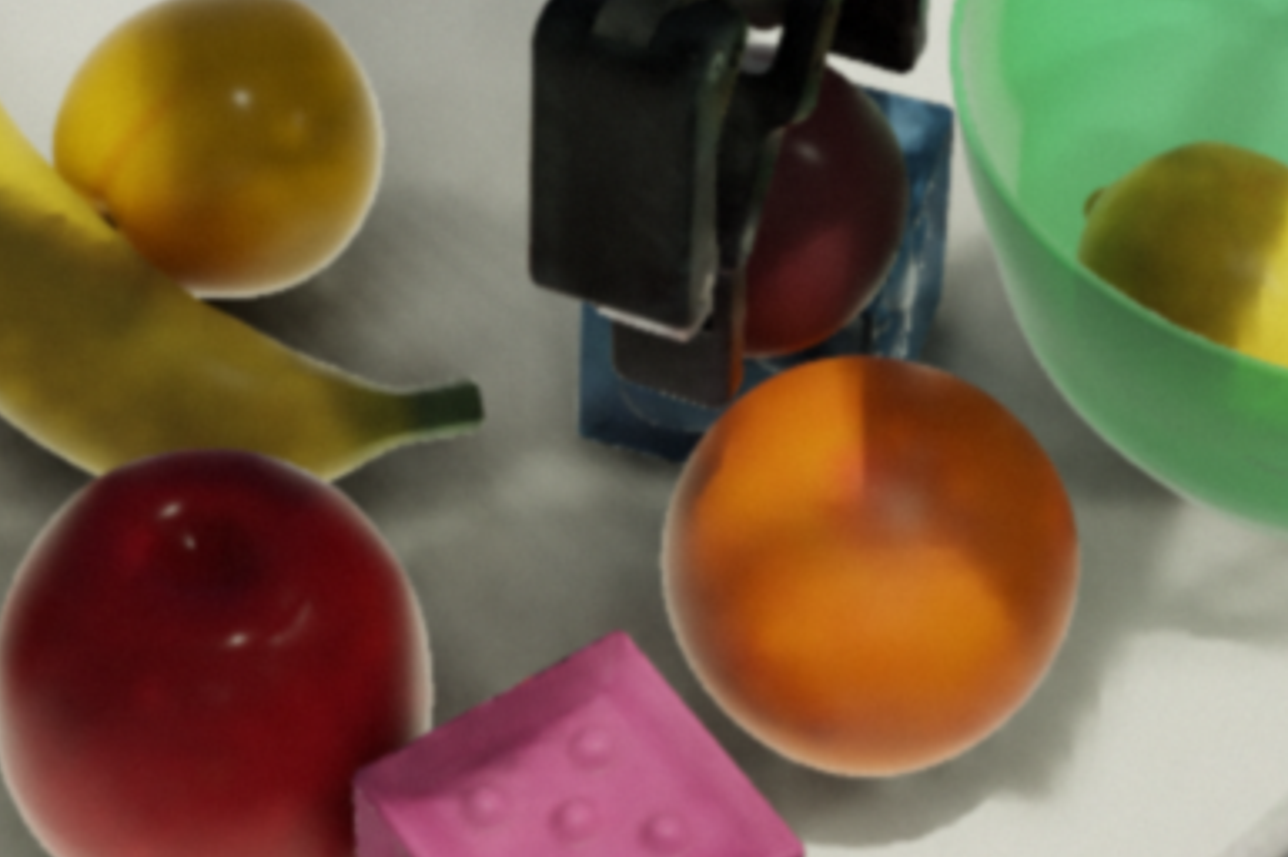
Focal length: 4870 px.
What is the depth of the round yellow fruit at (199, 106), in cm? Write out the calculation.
Real size ≈ 5.9 cm
Edge pixels: (116, 27), (345, 244)
Apparent size = √((345 − 116)² + (244 − 27)²) = 315 px
Distance from the camera = focal length × real size / apparent size = 4870 × 5.9 / 315 = 91.2 cm
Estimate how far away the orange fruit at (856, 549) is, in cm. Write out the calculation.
Real size ≈ 7.0 cm
Edge pixels: (722, 415), (1016, 709)
Apparent size = √((1016 − 722)² + (709 − 415)²) = 416 px
Distance from the camera = focal length × real size / apparent size = 4870 × 7.0 / 416 = 81.9 cm
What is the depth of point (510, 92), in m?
0.961
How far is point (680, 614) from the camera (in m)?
0.827
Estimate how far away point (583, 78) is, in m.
0.721
